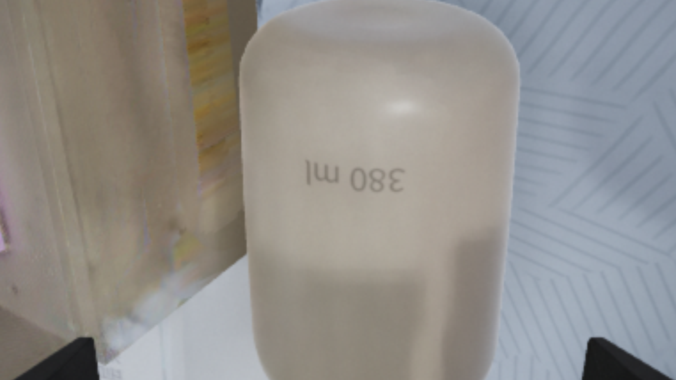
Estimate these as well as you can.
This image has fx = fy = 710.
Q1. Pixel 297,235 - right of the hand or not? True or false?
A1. False.

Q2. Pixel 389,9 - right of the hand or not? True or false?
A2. True.

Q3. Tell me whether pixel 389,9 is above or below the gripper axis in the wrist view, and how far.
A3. Up 5.4 centimetres.

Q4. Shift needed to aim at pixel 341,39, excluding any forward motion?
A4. Right 0.1 centimetres; up 5.5 centimetres.

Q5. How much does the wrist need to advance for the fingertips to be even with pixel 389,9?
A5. ~7.7 centimetres.

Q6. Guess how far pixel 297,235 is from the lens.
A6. ~17.6 centimetres.

